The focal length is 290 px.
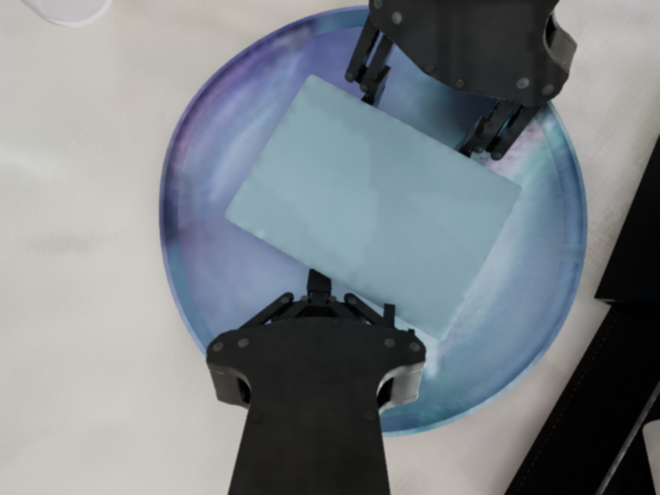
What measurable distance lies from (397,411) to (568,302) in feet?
0.368

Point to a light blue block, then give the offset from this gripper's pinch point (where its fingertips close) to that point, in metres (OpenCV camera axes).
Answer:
(414, 239), offset (0.051, -0.023, -0.025)

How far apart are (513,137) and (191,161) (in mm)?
183

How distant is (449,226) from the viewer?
0.157 meters

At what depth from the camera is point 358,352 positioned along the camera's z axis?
0.381 feet

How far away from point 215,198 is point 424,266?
0.137 m

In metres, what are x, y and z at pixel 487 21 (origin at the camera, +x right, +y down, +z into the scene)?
(0.060, -0.086, 0.112)

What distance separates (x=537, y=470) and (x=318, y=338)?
0.164m

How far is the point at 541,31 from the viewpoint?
0.107 metres

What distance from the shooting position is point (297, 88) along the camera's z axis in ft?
0.663

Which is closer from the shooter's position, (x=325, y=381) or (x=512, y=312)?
(x=325, y=381)

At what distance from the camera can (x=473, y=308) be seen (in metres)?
0.187

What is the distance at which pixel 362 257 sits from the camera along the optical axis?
15.6 cm

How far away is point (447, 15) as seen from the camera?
0.117m

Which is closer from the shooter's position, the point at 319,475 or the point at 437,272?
the point at 319,475

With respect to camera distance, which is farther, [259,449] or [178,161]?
[178,161]

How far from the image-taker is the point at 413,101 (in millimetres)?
204

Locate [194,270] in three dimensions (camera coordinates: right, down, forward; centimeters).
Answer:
(-8.4, 1.4, 18.2)
